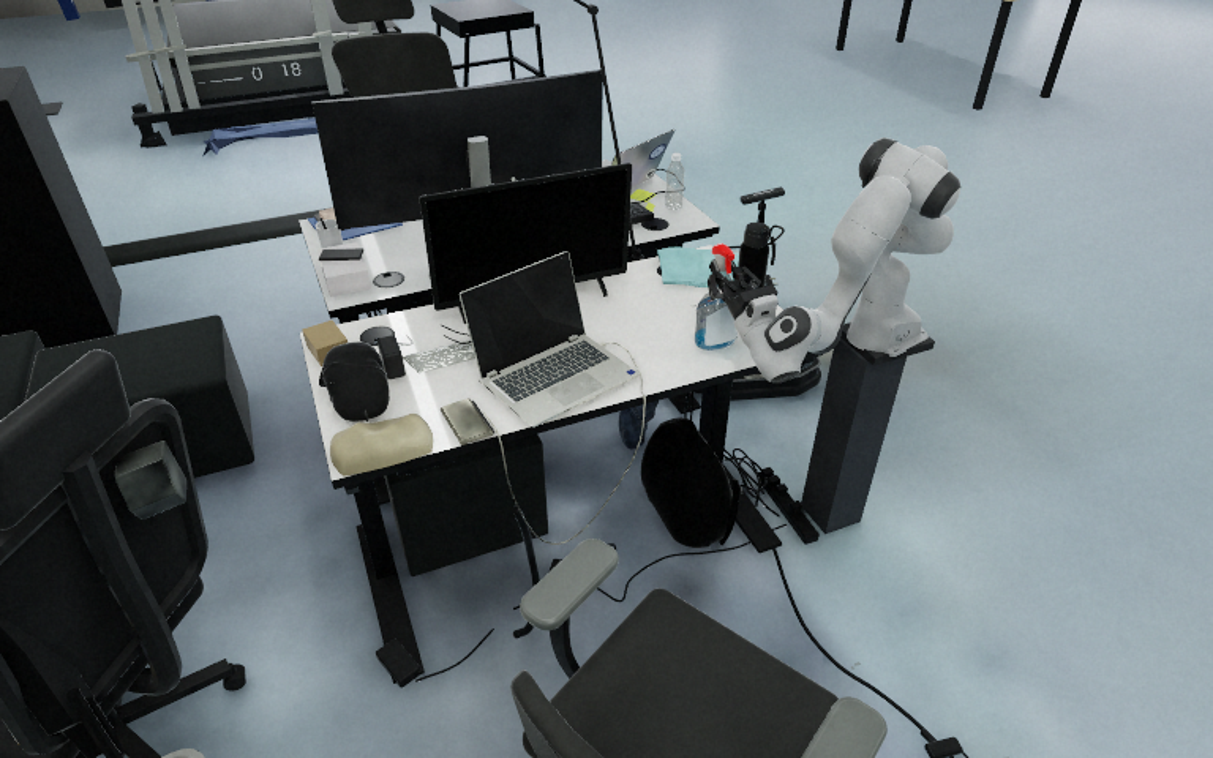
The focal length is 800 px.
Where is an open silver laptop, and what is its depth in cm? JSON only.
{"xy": [504, 327], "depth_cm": 195.2}
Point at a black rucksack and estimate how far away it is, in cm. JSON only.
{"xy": [686, 466], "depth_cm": 246.8}
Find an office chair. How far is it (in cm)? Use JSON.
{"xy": [676, 662], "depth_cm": 166.4}
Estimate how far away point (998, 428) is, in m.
3.00
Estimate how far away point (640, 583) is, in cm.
243.5
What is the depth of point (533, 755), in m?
1.54
